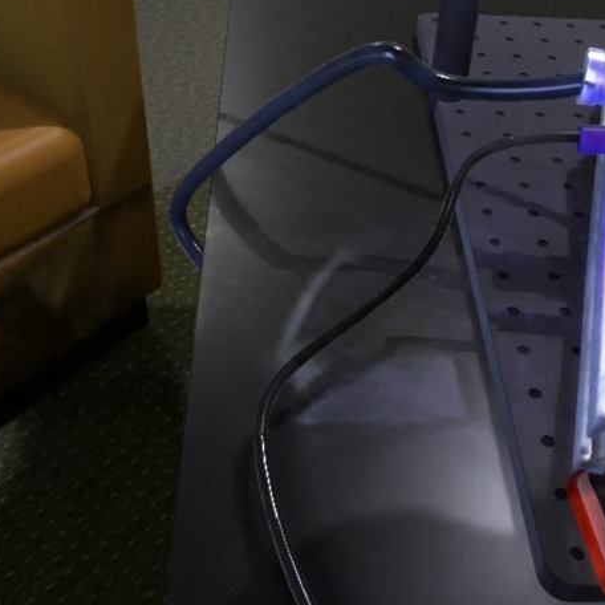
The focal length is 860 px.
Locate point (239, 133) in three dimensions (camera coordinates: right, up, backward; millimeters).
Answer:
(-35, 93, -472)

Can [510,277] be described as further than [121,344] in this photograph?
No

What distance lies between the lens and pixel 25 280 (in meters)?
1.141

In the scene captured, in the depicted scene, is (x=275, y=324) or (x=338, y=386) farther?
(x=275, y=324)

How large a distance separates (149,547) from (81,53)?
2.078 feet

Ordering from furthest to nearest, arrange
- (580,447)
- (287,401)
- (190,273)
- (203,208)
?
1. (203,208)
2. (190,273)
3. (287,401)
4. (580,447)

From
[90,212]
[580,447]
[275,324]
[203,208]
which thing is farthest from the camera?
[203,208]

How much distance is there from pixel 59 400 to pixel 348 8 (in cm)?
86.0

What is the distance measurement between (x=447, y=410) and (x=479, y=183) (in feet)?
0.522

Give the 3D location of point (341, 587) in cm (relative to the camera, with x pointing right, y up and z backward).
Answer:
(1.4, -10.4, -31.8)

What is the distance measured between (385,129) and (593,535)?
1.001 feet

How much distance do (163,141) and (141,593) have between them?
1033mm

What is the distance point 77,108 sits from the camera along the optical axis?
1083 millimetres

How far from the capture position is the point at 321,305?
0.423 metres

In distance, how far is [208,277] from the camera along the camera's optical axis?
17.14 inches

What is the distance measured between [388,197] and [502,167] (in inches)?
2.73

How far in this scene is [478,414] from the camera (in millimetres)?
377

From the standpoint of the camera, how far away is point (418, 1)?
0.675 meters

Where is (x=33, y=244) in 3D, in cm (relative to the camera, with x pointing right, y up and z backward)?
(-34.8, 7.5, -113.0)

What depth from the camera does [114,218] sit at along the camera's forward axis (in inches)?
47.89

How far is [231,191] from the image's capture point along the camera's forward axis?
488mm

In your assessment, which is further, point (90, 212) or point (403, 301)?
point (90, 212)

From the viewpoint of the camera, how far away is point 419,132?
53.9cm
